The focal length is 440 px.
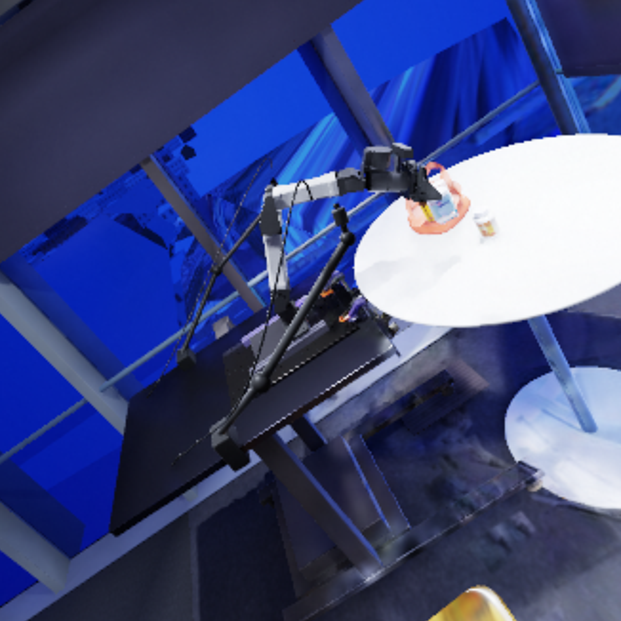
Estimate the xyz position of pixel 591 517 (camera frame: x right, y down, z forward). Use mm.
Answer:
(901, 637, 1869)

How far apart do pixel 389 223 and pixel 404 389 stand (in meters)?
1.164

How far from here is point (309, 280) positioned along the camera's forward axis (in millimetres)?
1748

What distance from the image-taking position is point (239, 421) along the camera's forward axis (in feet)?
4.502

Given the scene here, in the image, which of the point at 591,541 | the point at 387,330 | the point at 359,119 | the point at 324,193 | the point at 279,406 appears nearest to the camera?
the point at 324,193

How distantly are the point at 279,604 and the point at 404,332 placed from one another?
1519mm

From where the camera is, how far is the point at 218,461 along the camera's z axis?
4.263ft

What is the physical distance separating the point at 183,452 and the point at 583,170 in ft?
4.780

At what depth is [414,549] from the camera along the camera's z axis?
1938 mm

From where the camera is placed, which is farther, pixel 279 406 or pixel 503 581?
pixel 503 581

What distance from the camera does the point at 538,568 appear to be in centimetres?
184.0

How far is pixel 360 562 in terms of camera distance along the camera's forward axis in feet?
6.229

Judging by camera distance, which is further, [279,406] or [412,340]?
[412,340]

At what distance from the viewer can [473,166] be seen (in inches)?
68.47

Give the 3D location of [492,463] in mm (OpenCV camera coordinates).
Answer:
(695, 565, 2146)

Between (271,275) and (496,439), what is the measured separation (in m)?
1.357

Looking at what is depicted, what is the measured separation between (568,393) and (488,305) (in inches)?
34.87

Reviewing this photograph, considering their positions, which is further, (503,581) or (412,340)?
(412,340)

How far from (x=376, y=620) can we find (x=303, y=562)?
0.994 feet

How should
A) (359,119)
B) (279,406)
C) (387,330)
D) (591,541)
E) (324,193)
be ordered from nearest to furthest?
(324,193), (279,406), (387,330), (591,541), (359,119)

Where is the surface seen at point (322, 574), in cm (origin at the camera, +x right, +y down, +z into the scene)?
(0.0, 96.7, 200.3)

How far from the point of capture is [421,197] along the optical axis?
125.7 cm

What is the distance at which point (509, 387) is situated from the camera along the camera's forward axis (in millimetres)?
2346
